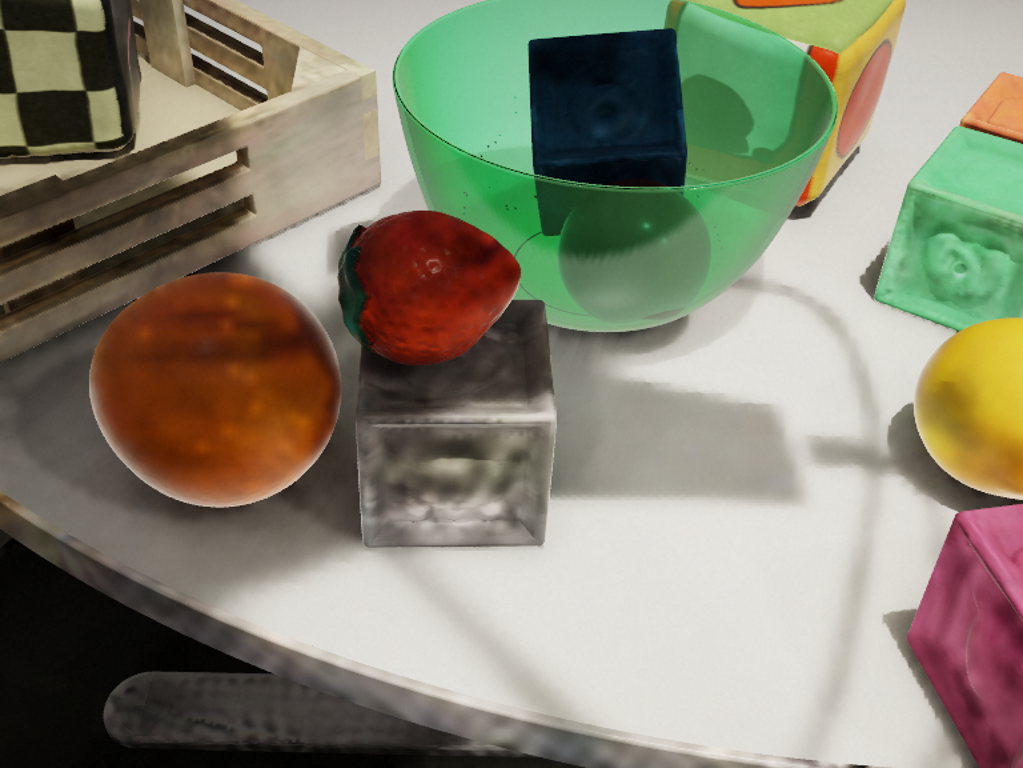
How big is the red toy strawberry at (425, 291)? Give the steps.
Physical size ≈ 4.5 cm
Edge pixels: (343, 250), (492, 325)
Apparent size = √((492 - 343)² + (325 - 250)²) = 167 px
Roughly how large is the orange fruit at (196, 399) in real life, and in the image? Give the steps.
Physical size ≈ 6.8 cm
Edge pixels: (109, 443), (327, 334)
Apparent size = √((327 - 109)² + (443 - 334)²) = 244 px
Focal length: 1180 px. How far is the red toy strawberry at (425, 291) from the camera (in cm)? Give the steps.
Distance from the camera = focal length × physical size / apparent size = 1180 × 4.5 / 167 = 31.8 cm
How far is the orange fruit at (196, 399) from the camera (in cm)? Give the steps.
Distance from the camera = focal length × physical size / apparent size = 1180 × 6.8 / 244 = 32.9 cm
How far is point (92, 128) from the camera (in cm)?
49.5
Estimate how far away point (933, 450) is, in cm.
36.8
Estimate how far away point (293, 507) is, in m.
0.364
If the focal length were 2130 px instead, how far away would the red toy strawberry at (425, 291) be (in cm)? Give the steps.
Distance from the camera = focal length × physical size / apparent size = 2130 × 4.5 / 167 = 57.4 cm
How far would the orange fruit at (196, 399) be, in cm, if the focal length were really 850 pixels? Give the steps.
Distance from the camera = focal length × physical size / apparent size = 850 × 6.8 / 244 = 23.7 cm
